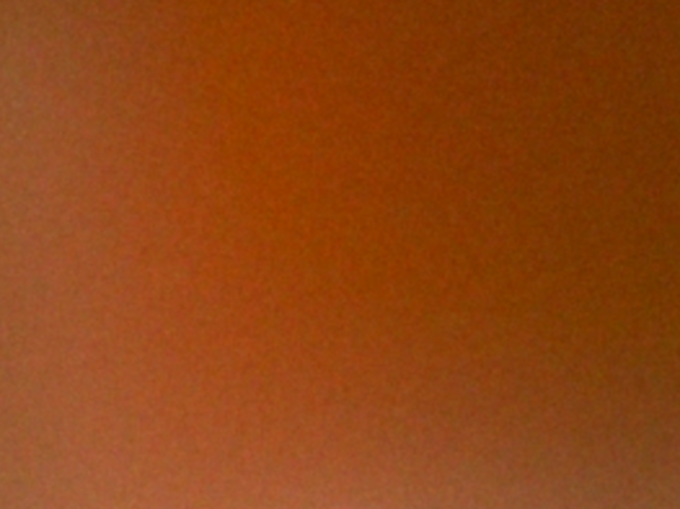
From the viewpoint of this photo, the spot at (37, 197) is 4.8 in away.
The estimated depth of the spot at (464, 280) from the camera is 4.9 in.
Relative to the camera, the spot at (350, 37) sits at a depth of 5.0 in.
Measured point to point, the spot at (37, 197) and the spot at (464, 280) are 1.1 in apart.
From where the picture was taken, the spot at (239, 370) is about 4.7 in away.
From the look of it, the spot at (492, 40) is 5.1 in from the camera.
